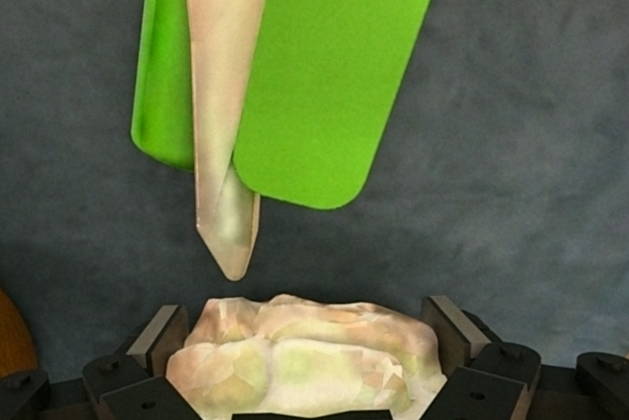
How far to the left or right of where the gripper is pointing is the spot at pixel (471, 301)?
Right by 6.8 cm.

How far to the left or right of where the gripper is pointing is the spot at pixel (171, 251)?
Left by 5.0 cm.

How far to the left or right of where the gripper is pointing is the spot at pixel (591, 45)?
Right by 8.7 cm.

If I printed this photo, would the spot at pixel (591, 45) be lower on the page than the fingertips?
No.

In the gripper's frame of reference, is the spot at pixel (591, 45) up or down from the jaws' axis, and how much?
Up by 9.0 cm.

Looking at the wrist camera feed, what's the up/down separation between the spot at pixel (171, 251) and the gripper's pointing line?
Up by 2.0 cm.

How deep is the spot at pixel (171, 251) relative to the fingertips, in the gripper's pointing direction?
Roughly 2.2 cm.

